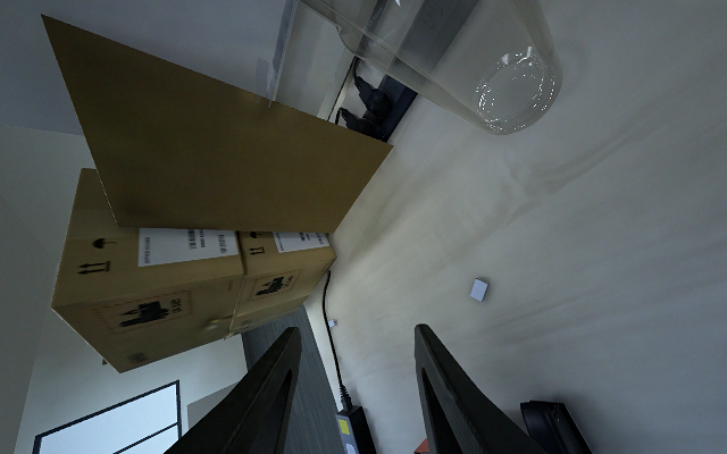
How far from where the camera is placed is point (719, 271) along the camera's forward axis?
0.128 m

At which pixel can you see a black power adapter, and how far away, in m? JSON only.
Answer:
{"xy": [356, 428], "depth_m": 0.379}

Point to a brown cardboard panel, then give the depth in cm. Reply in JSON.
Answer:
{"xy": [134, 132], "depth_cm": 19.7}

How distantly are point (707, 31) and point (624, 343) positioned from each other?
20.5 centimetres

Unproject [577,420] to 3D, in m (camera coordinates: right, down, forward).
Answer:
(0.180, 0.162, 0.179)

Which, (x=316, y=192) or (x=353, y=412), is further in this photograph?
(x=353, y=412)

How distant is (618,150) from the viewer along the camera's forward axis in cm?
15.4

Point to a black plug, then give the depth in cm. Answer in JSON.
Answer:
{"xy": [375, 106], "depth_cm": 28.2}

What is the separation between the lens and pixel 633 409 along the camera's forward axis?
6.13 inches

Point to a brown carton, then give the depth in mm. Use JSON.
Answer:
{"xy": [266, 288], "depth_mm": 399}

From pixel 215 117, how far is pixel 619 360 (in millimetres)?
398

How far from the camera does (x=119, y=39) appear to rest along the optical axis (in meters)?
0.156

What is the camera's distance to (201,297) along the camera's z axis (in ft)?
1.058

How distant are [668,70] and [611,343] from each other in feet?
0.626

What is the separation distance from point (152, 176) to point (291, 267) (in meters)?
0.218

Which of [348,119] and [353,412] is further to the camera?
[353,412]

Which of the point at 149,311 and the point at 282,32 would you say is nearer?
the point at 282,32

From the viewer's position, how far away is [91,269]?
243mm

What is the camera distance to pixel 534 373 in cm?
19.9

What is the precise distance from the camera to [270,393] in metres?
0.063

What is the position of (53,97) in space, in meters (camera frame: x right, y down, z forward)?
(-0.239, -0.100, 0.164)
